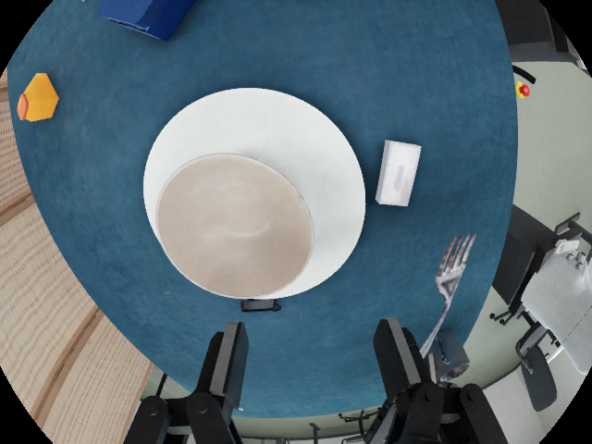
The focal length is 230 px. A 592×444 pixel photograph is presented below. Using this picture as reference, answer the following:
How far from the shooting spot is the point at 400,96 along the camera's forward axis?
0.16m

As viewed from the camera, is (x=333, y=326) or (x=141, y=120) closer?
(x=141, y=120)

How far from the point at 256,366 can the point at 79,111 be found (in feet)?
1.54

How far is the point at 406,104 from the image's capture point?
0.16 m

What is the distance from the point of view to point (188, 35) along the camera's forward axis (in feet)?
0.44

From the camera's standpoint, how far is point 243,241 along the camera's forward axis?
21.0 cm

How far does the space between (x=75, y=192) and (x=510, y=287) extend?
0.77 m

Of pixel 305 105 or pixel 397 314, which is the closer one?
pixel 305 105

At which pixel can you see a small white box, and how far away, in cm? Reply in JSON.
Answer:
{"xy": [392, 170], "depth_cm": 18.0}

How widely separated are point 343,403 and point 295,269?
558mm

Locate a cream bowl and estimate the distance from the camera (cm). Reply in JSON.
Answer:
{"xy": [227, 212], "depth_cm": 20.1}

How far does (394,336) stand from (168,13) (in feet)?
0.85

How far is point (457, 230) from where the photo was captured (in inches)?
8.69

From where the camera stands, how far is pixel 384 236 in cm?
22.3

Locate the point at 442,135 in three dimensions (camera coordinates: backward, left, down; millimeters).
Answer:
(-173, -139, -82)

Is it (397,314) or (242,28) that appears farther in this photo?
(397,314)

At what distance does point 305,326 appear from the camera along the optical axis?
0.29 m

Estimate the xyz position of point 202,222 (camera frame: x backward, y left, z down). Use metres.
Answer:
(-0.194, 0.085, 0.000)

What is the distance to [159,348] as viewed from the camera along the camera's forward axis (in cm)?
34.2

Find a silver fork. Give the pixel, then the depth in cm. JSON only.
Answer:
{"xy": [442, 281], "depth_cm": 13.5}
